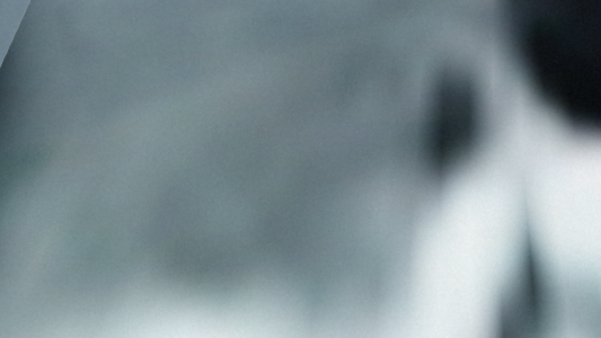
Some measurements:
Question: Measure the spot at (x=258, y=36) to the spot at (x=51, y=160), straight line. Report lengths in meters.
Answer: Around 0.029 m.

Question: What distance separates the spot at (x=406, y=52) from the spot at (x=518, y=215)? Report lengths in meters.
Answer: Around 0.032 m.

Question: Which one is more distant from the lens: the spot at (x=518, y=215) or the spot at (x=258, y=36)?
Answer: The spot at (x=258, y=36).

